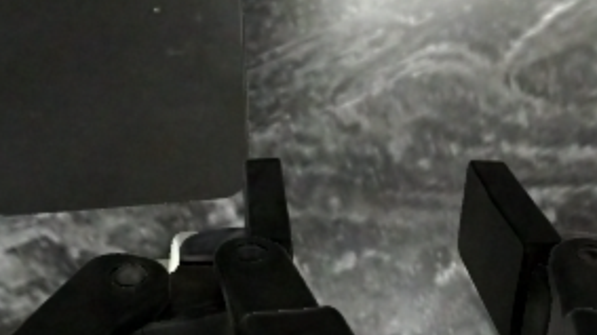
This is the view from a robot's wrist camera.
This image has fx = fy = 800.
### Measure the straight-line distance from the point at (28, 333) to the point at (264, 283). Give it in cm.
3.3 centimetres

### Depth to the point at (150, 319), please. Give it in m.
0.111 metres

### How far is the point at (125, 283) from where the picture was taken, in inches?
4.4 inches

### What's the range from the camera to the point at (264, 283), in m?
0.113 metres

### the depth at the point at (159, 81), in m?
0.340 metres

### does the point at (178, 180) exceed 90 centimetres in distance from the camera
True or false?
false

